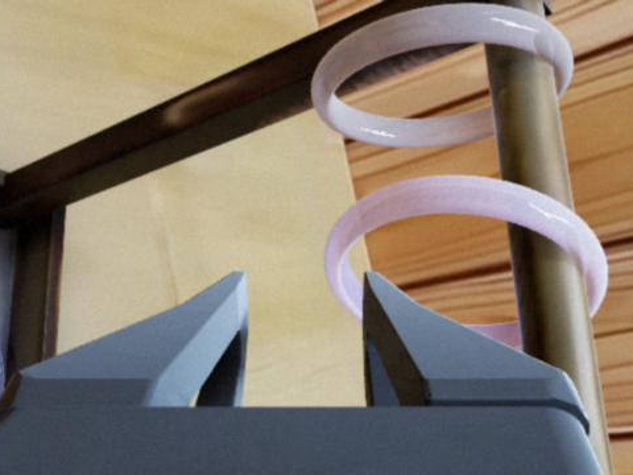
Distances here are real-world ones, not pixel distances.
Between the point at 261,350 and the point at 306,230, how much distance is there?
0.109 metres

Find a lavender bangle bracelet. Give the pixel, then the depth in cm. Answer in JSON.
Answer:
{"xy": [464, 194], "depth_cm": 16.2}

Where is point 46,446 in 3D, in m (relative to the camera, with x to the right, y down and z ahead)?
(-0.030, 0.023, 0.085)

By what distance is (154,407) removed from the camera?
0.288 ft

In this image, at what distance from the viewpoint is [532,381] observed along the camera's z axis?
0.300 ft

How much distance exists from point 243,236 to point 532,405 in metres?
0.404

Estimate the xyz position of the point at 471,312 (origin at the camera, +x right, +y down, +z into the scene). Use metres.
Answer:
(0.119, 0.057, 0.580)

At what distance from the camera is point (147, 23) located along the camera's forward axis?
18.01 inches

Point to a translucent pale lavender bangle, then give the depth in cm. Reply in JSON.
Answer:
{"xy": [393, 135], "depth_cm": 23.0}

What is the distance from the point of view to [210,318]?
124 millimetres

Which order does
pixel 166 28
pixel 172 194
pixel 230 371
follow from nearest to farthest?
1. pixel 230 371
2. pixel 172 194
3. pixel 166 28

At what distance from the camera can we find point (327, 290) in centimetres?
55.3

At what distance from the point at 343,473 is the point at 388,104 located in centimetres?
55.4

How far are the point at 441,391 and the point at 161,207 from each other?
1.177 feet

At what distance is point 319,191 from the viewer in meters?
0.575

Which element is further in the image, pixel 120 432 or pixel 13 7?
pixel 13 7

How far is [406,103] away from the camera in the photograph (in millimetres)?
607

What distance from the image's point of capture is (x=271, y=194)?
52.2cm

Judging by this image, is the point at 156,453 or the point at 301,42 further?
the point at 301,42
